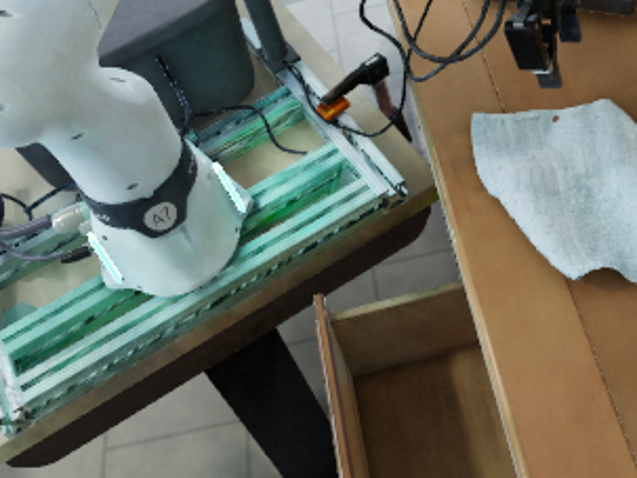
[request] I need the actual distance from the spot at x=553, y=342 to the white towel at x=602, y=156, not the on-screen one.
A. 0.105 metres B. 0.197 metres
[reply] B
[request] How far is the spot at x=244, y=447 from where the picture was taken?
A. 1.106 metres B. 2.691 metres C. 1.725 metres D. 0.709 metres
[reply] C
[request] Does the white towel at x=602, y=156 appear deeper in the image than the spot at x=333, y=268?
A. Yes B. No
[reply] B
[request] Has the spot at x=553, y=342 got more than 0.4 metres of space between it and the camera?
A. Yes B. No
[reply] A
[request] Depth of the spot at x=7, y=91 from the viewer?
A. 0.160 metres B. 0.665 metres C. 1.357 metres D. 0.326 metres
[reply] B
